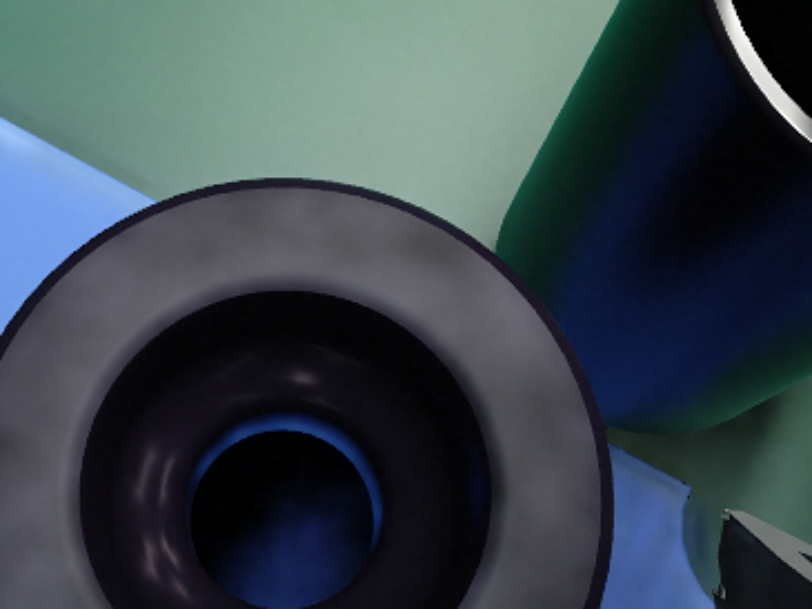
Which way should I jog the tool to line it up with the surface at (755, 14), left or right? right
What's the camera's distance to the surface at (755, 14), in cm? about 19.1 cm
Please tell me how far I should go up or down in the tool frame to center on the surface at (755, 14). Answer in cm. 4.0 cm up
